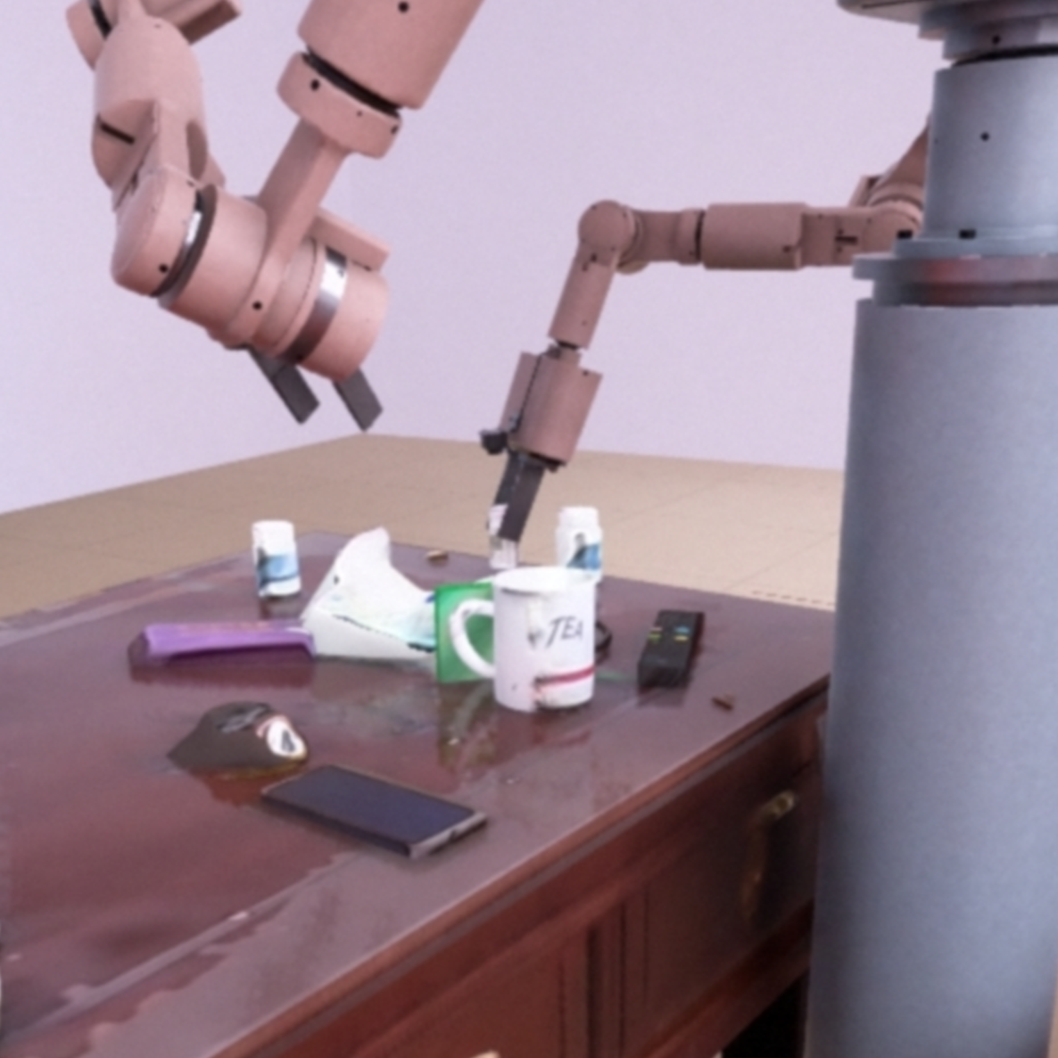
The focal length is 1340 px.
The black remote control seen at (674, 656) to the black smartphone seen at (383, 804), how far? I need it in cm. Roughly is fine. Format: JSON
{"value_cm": 36}
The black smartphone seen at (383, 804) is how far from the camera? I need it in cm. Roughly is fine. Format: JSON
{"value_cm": 89}
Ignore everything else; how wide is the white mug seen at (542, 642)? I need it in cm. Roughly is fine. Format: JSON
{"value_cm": 11}
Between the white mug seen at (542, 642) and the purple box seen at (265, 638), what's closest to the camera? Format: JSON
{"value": "white mug"}
